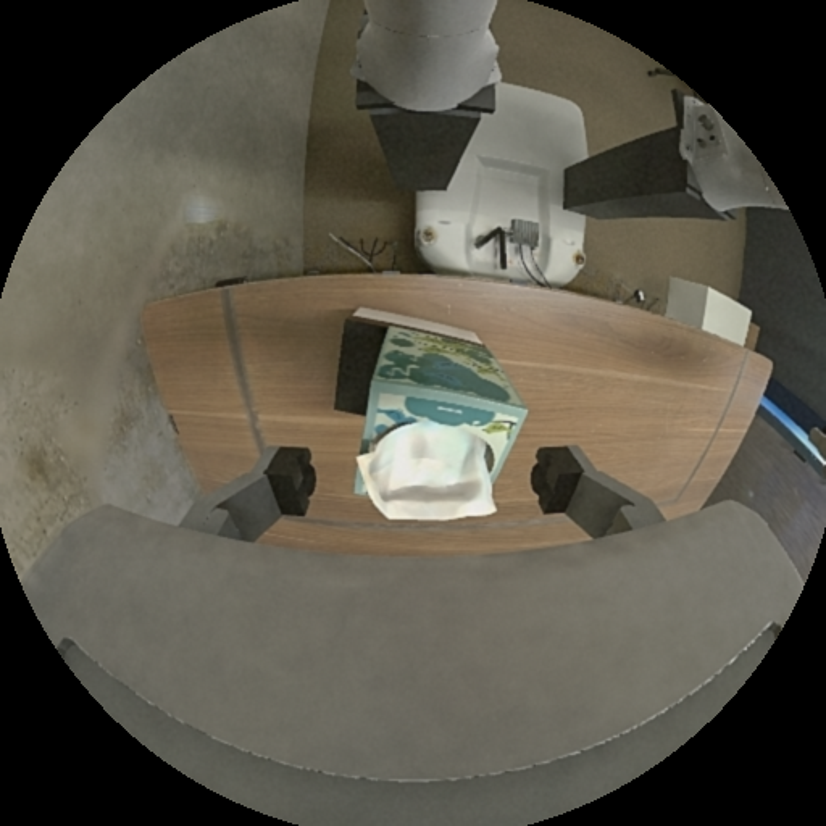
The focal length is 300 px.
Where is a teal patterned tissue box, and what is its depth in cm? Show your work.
Pixel: (413, 376)
Opposite edges: (369, 389), (522, 421)
Size in the image = sqrt((522 - 369)**2 + (421 - 389)**2) = 156 px
Actual size ~ 11.0 cm
Depth = focal length * actual size / size in the image = 300 * 11.0 / 156 = 21.2 cm
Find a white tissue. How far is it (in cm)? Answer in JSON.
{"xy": [392, 476], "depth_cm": 19.0}
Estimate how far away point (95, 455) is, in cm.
27.2
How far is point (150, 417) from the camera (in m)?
0.411
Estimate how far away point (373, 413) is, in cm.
20.2
